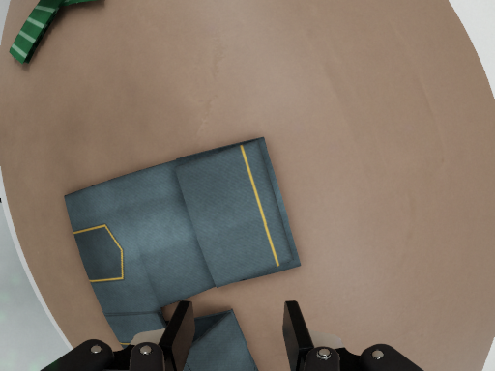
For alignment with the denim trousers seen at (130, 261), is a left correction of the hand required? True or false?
true
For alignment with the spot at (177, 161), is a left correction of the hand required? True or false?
true
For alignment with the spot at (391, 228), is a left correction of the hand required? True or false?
false
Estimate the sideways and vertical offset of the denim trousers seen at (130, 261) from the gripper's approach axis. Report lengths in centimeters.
Go 12.1 cm to the left and 2.0 cm down.
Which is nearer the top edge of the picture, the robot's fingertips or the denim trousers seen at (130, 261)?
The denim trousers seen at (130, 261) is nearer the top of the picture than the robot's fingertips.
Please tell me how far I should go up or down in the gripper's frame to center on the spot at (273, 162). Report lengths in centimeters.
The up/down offset of the spot at (273, 162) from the tool axis, in gripper coordinates, is 8.2 cm up.
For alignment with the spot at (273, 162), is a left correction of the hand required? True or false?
false
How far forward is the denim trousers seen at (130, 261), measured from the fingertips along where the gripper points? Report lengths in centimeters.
10.8 cm from the fingertips.
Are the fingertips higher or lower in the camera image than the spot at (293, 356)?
In the camera image, the fingertips appear higher than the spot at (293, 356).
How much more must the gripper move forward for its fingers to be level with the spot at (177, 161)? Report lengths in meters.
0.114 m in the pointing direction.
